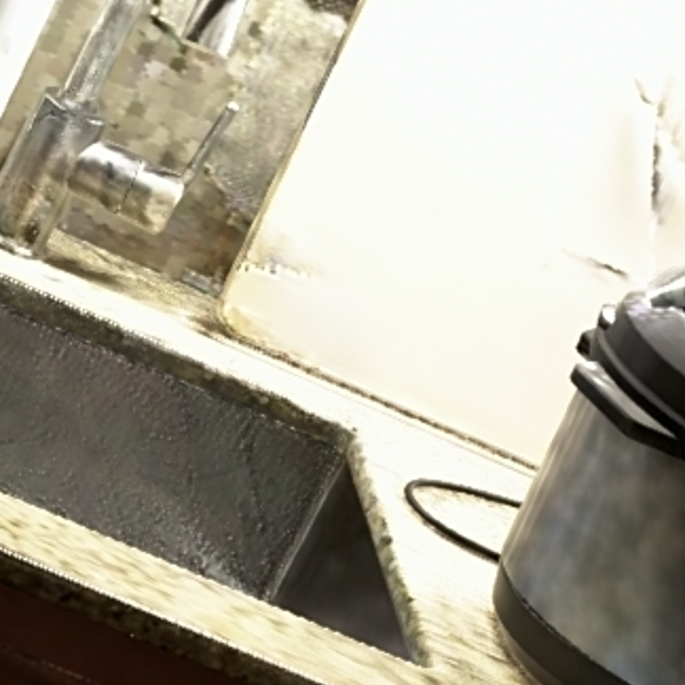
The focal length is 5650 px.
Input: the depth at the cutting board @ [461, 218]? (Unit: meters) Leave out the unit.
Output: 3.80
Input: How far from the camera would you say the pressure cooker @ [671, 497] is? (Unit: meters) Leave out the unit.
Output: 3.38
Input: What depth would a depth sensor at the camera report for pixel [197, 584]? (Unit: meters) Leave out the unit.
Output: 3.34
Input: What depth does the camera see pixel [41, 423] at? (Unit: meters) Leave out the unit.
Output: 3.73
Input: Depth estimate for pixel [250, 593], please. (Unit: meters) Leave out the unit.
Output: 3.79
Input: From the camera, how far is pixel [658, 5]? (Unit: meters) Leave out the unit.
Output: 3.79
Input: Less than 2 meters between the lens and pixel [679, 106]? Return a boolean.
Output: false
